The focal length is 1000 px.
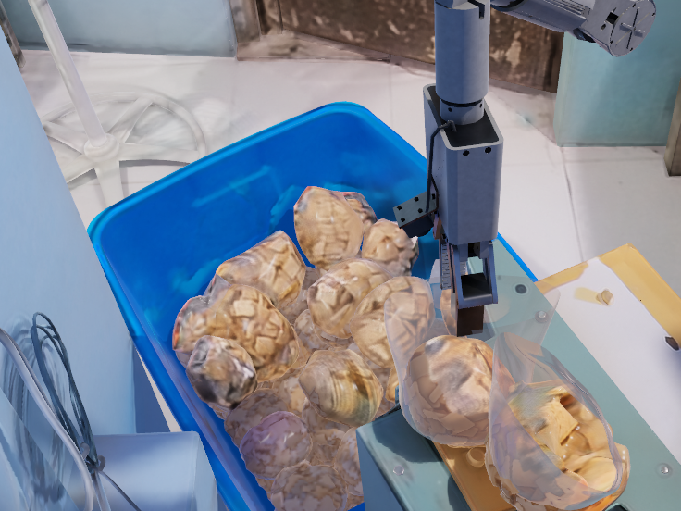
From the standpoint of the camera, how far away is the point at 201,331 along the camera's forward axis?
1703 mm

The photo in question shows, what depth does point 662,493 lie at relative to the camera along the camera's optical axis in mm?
954

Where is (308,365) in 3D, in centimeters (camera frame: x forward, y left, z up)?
(158.9, 5.0, -17.3)

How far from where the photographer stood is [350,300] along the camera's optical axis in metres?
1.679

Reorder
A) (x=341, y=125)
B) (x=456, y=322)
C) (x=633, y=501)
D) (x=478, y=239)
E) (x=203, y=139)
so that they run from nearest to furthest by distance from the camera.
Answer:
(x=478, y=239), (x=456, y=322), (x=633, y=501), (x=341, y=125), (x=203, y=139)

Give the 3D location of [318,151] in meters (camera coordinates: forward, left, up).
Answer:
(1.848, 0.040, 0.193)

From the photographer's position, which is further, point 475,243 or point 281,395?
point 281,395

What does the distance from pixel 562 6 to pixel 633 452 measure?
45.3cm

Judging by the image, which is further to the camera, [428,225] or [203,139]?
[203,139]

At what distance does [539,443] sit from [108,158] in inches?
67.63

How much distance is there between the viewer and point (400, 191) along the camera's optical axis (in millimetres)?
1788

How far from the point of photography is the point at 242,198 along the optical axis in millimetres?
1827

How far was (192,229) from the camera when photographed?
180.7cm

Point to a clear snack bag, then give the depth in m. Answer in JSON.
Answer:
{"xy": [542, 453], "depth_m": 0.800}

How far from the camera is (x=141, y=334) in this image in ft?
5.055

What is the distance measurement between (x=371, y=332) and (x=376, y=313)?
0.033 meters

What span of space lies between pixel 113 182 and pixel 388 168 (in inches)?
32.68

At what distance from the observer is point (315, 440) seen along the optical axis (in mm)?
1615
